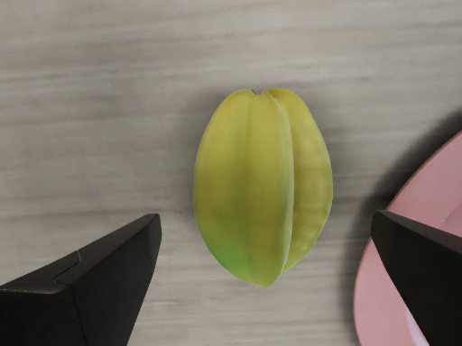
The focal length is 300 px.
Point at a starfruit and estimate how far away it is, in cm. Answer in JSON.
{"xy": [247, 170], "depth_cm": 11.4}
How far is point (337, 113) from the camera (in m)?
0.15
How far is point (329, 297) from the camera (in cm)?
19.3
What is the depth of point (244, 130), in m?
0.11
